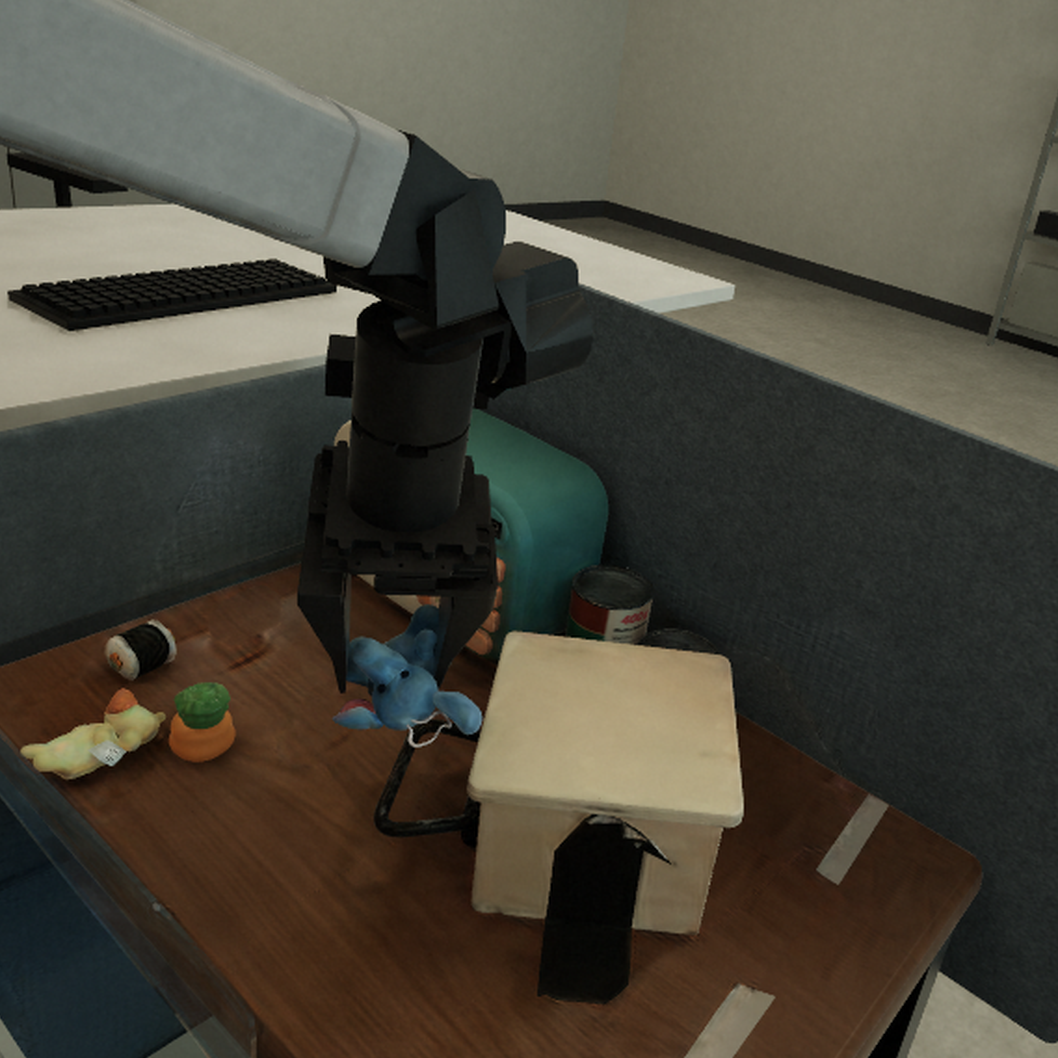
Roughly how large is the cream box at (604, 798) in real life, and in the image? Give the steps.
Physical span ≈ 20.6 cm
Opposite edges: (581, 1001), (623, 643)
Apparent span = √((623 - 581)² + (1001 - 643)²) = 360 px
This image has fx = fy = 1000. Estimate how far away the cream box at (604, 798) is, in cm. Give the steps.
Distance = focal length × physical span / apparent span = 1000 × 20.6 / 360 = 57.2 cm
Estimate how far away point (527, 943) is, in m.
0.55
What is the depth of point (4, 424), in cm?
91.1
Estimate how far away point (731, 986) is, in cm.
54.8
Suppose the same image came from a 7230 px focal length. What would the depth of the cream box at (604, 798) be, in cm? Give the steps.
Distance = focal length × physical span / apparent span = 7230 × 20.6 / 360 = 413.7 cm
